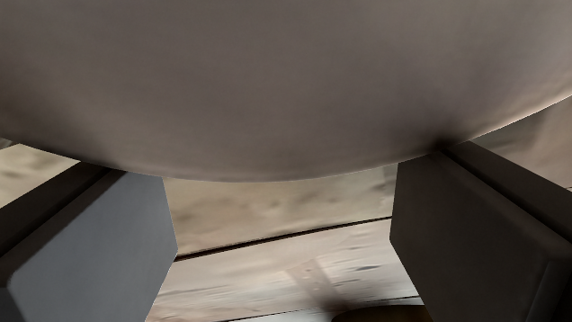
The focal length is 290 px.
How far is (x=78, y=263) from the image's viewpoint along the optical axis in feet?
0.120

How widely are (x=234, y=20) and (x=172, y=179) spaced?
0.221ft

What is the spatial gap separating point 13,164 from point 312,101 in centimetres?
8.7

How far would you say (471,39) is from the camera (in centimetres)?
3.5

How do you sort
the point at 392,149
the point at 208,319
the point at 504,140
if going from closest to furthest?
the point at 392,149 < the point at 504,140 < the point at 208,319

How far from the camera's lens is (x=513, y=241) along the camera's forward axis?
32mm

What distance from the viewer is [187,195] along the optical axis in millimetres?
95

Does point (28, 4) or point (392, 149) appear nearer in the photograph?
point (28, 4)

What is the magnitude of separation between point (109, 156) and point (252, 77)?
2.7 centimetres

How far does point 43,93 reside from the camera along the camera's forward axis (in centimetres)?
3.6

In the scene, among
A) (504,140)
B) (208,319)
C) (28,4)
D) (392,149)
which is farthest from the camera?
(208,319)

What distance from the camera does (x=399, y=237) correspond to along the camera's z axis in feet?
0.211

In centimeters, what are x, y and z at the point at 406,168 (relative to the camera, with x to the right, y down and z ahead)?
(2.4, 0.2, 5.9)

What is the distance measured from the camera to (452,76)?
3.9cm

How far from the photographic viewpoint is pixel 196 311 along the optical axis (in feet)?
0.648

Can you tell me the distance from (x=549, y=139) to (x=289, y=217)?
0.080 metres

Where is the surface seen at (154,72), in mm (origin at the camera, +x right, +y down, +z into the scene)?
(-16, -11, 35)

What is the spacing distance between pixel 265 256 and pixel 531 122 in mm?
106

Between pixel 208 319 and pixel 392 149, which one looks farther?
pixel 208 319

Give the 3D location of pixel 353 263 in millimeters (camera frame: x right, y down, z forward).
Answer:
(33, 51, 146)

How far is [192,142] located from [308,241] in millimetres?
89

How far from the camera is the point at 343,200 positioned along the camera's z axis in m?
0.101

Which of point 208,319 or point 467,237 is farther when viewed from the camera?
point 208,319
